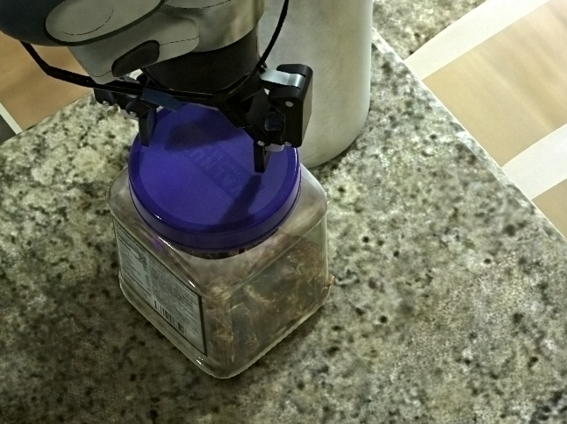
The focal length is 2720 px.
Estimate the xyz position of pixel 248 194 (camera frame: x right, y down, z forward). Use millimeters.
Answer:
(-23, -11, 1792)

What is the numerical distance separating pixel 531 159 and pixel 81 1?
68.1 cm

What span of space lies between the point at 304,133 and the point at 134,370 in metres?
0.274

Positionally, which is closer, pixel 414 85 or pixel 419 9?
pixel 414 85

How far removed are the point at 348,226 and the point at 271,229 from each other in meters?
0.190

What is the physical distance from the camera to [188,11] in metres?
1.587

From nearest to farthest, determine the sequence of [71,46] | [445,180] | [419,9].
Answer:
1. [71,46]
2. [445,180]
3. [419,9]

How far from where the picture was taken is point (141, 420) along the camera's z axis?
190.1cm

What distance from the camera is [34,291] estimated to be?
1958mm

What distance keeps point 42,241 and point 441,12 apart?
1.393ft

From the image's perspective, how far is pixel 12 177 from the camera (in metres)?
2.011

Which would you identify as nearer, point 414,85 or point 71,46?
point 71,46

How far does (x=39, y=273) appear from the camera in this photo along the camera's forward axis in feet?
6.451

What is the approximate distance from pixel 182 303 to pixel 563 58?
0.462 meters

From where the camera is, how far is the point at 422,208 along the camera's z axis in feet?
6.516

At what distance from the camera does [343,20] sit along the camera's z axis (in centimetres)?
187.5

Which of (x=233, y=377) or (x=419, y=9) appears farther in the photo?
(x=419, y=9)

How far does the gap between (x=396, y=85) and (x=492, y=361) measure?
246 mm

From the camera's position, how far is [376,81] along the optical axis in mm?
2047

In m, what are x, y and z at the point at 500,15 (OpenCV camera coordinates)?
(0.175, -0.158, 2.184)

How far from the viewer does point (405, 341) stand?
1928mm

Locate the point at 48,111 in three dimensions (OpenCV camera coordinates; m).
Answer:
(-0.277, -0.119, 3.213)

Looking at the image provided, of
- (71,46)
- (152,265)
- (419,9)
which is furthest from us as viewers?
(419,9)
